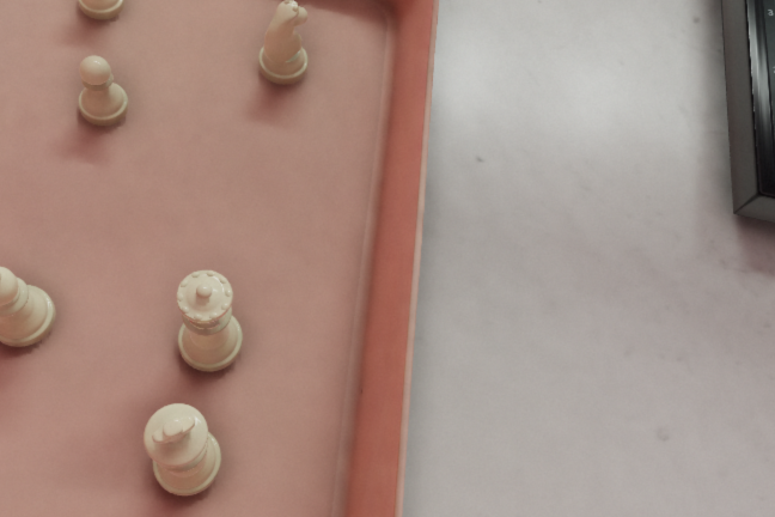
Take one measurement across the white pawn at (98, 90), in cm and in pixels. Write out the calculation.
Physical span ≈ 1.3 cm
Edge pixels: (82, 90), (124, 90)
Span in the image = 124 − 82 = 42 px
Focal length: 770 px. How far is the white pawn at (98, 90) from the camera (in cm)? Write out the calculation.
Distance from the camera = focal length × physical span ÷ span in the image = 770 × 1.3 ÷ 42 = 23.8 cm
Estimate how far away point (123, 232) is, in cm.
23.4
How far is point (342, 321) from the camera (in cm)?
23.3
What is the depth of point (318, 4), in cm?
28.3
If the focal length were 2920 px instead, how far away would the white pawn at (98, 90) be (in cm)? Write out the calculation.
Distance from the camera = focal length × physical span ÷ span in the image = 2920 × 1.3 ÷ 42 = 90.4 cm
